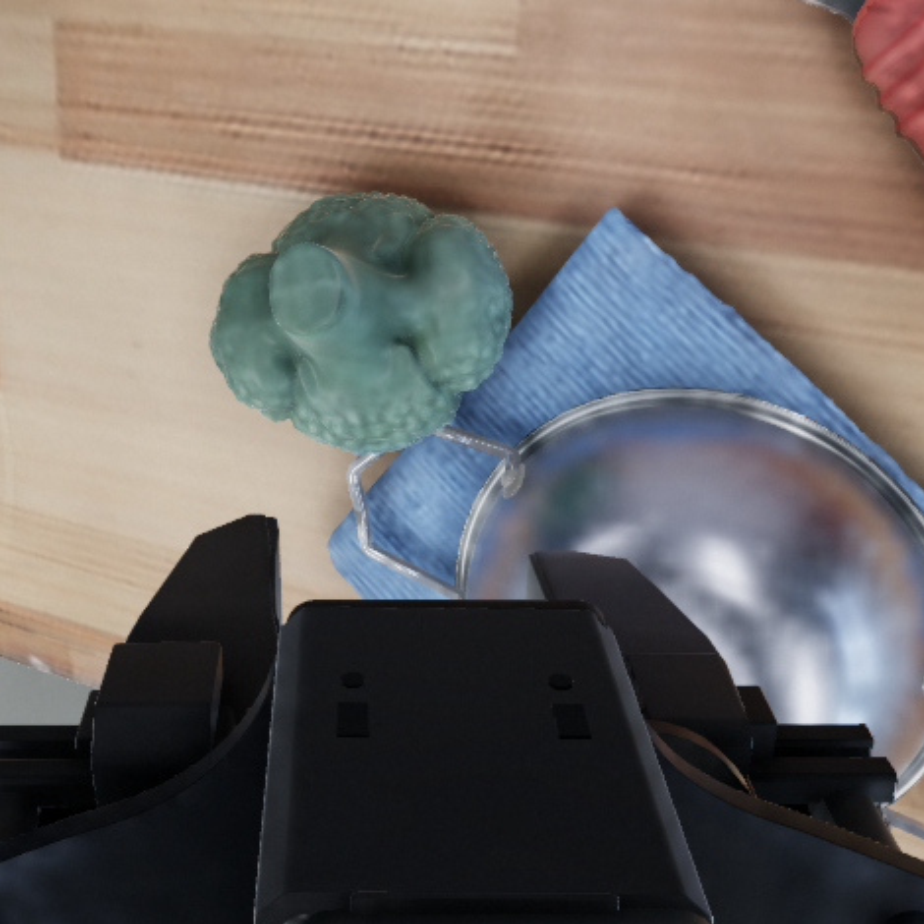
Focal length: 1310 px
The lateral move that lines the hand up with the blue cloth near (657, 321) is 1.9 in to the right.
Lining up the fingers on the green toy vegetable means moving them 0.1 in to the left and 0.9 in up.
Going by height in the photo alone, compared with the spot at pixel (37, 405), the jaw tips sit lower.
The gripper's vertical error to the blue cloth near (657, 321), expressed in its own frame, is 0.8 in up.
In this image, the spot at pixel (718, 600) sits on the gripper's right.
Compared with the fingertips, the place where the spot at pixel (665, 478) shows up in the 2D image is higher.
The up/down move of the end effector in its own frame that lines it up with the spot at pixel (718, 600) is 0.6 in down.
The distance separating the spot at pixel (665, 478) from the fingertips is 2.5 in.
